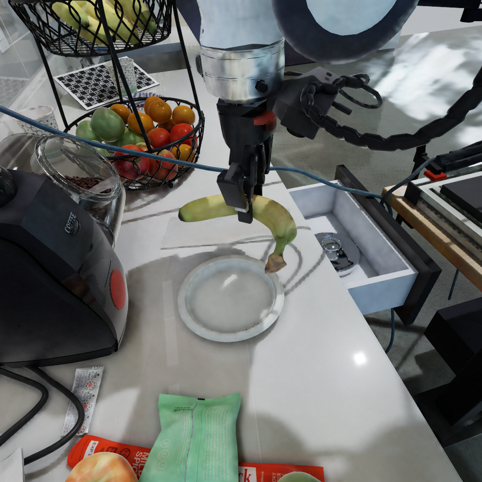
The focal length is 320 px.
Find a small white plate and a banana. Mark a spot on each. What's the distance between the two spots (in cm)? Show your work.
Small white plate: pixel (234, 293), depth ≈ 46.9 cm
Banana: pixel (269, 213), depth ≈ 44.5 cm
Offset in the image plane ≈ 12.5 cm
Depth offset = 46.9 − 44.5 = 2.4 cm
Straight-line distance = √(offset in the image plane² + depth offset²) = √(12.5² + 2.4²) = 12.7 cm
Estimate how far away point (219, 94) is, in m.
0.338
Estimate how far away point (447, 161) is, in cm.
64.1
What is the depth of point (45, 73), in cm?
107.6
